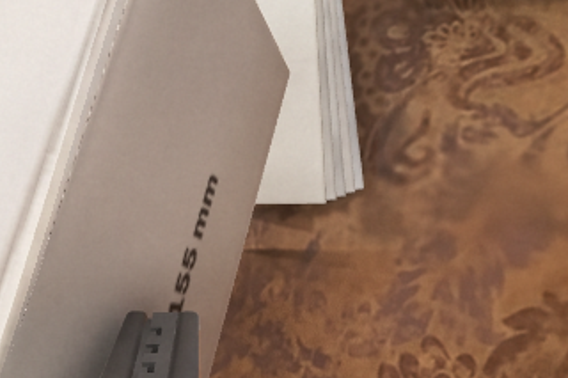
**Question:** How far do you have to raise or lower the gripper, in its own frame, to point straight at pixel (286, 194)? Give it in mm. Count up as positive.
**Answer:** -39

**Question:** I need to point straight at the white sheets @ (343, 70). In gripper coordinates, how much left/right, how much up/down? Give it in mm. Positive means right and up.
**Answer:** 63, 20

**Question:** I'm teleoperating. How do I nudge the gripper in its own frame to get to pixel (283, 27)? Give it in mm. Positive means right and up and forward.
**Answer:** 34, 39, 181

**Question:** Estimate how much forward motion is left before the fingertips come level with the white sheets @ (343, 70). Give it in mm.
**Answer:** 178

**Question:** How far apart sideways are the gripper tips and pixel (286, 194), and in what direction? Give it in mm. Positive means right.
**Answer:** 38

